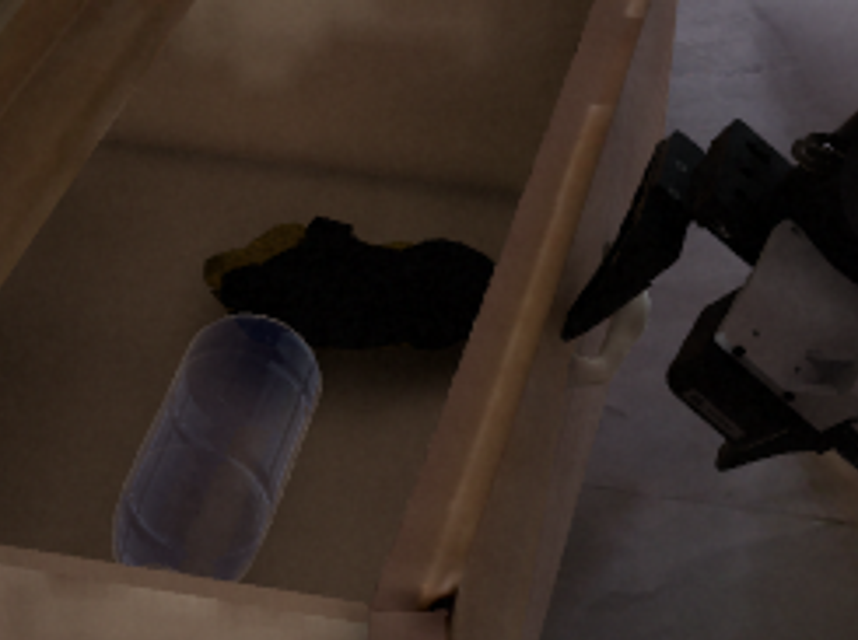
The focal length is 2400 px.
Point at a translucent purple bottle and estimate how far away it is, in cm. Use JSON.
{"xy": [232, 403], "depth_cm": 102.9}
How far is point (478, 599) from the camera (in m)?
0.799
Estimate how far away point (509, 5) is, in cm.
123.9
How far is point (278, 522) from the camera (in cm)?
106.5
